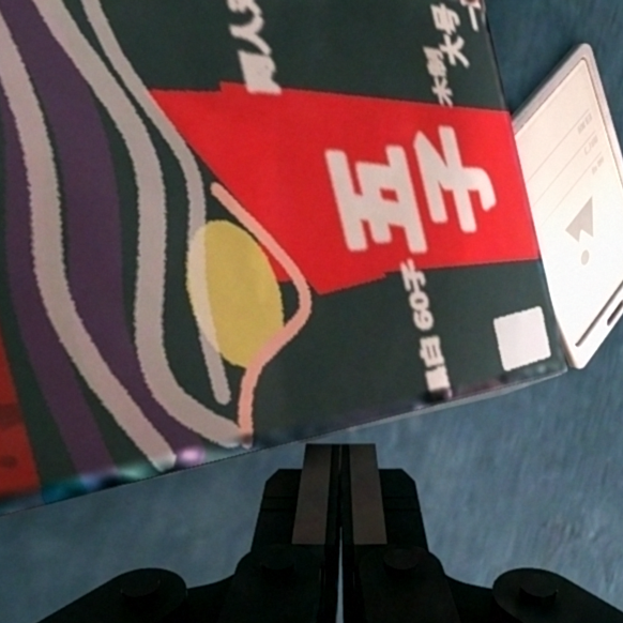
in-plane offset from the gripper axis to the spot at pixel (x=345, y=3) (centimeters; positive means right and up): (0.1, 8.8)
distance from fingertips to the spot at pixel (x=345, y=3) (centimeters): 10.1
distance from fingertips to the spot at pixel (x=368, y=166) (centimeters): 6.7
